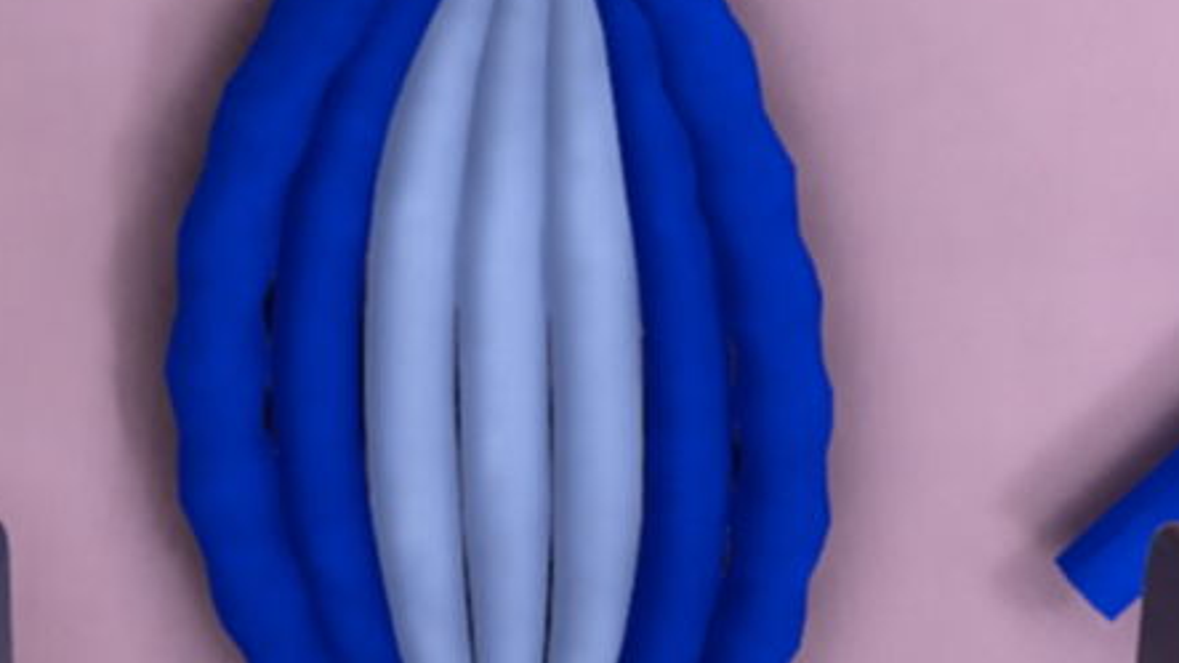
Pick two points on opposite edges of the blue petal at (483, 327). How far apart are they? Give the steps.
Actual span ≈ 3.8 cm
Opposite edges: (165, 362), (821, 291)
Span in the image = √((821 − 165)² + (362 − 291)²) = 660 px
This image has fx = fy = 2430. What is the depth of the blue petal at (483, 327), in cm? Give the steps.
Depth = focal length × actual span / span in the image = 2430 × 3.8 / 660 = 14.0 cm
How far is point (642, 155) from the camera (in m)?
0.14
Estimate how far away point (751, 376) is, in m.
0.14
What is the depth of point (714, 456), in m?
0.14
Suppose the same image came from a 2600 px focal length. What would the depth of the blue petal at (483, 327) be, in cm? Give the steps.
Depth = focal length × actual span / span in the image = 2600 × 3.8 / 660 = 15.0 cm
